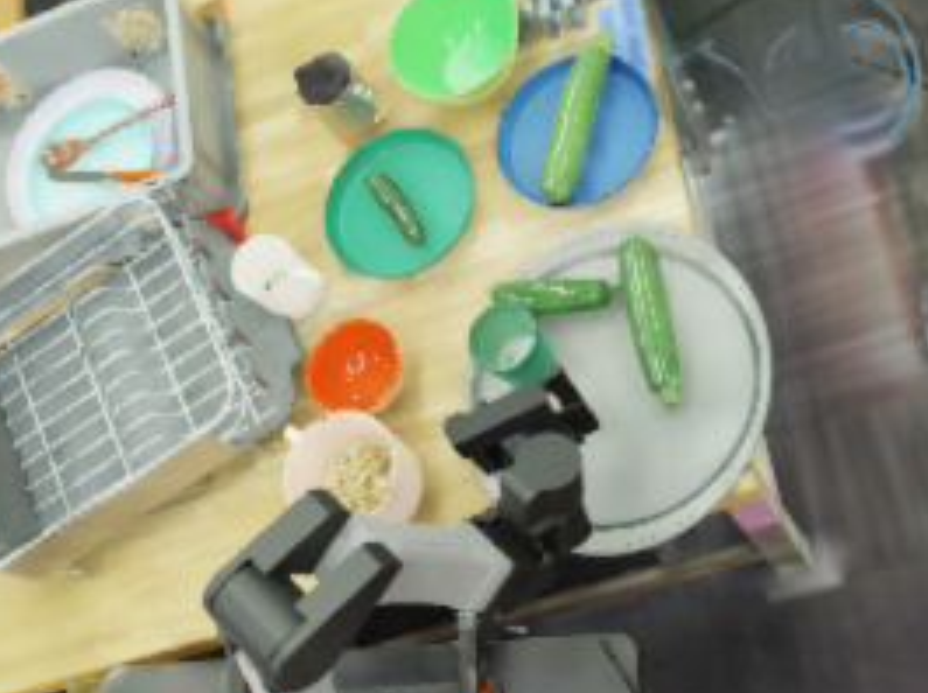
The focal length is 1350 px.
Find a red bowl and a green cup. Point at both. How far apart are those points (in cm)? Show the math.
Red bowl: pixel (365, 376), depth ~ 148.4 cm
Green cup: pixel (527, 334), depth ~ 141.2 cm
Difference across the image ~ 18.3 cm
Depth difference = 148.4 - 141.2 = 7.2 cm
Straight-line distance = sqrt(difference across the image**2 + depth difference**2) = sqrt(18.3**2 + 7.2**2) = 19.7 cm
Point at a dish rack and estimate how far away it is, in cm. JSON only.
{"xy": [197, 351], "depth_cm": 153.5}
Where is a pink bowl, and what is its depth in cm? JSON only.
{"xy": [313, 456], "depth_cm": 141.6}
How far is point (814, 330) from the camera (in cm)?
210.2
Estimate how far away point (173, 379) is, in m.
1.506
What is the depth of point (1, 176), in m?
1.737
